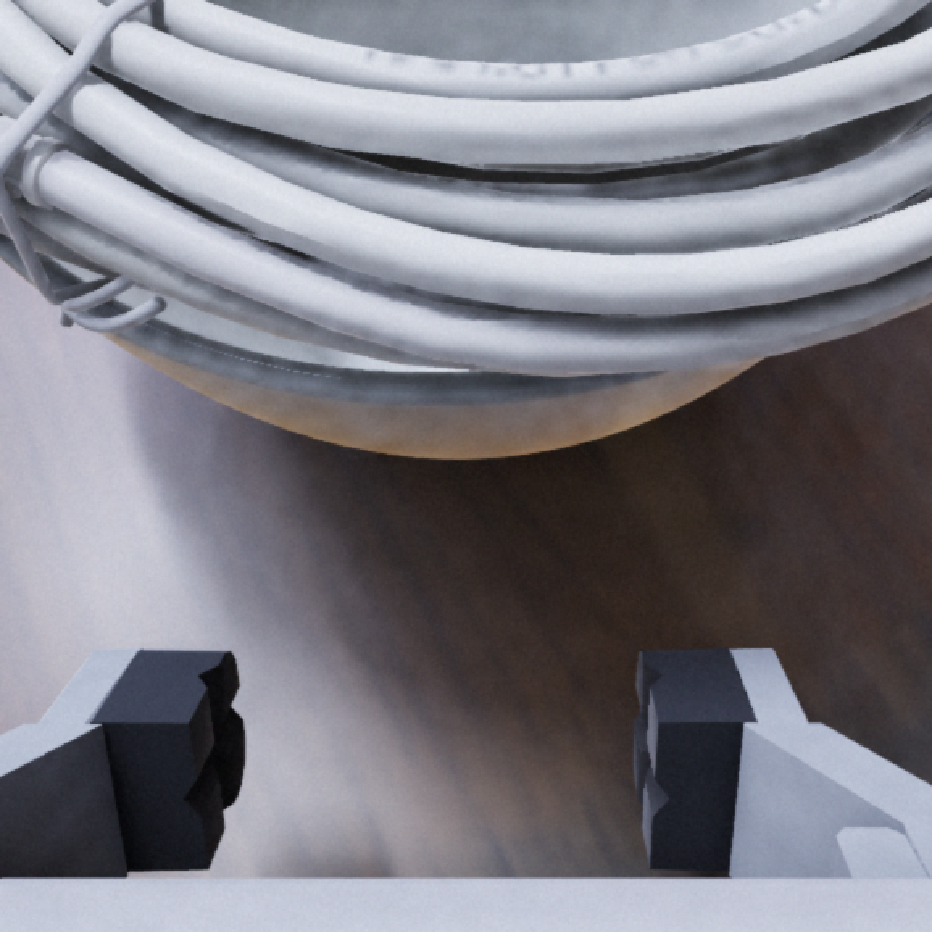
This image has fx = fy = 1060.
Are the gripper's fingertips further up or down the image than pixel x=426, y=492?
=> In the image, the gripper's fingertips appear further down.
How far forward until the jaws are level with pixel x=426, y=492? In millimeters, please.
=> Pixel x=426, y=492: 57 mm.
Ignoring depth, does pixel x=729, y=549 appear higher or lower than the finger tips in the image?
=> Pixel x=729, y=549 is higher in the image.
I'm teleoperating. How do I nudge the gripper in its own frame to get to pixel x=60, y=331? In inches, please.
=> It's 2.8 in left, 1.0 in up and 3.2 in forward.
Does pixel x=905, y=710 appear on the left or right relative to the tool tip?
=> For pixel x=905, y=710, it's right.
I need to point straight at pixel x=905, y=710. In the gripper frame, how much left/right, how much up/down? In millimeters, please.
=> The sideways and vertical offset from the gripper's axis to pixel x=905, y=710 is 67 mm right and 21 mm down.
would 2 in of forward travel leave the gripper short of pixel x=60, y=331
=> Yes
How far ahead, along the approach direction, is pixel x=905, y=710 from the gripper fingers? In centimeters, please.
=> It's 3.0 cm.
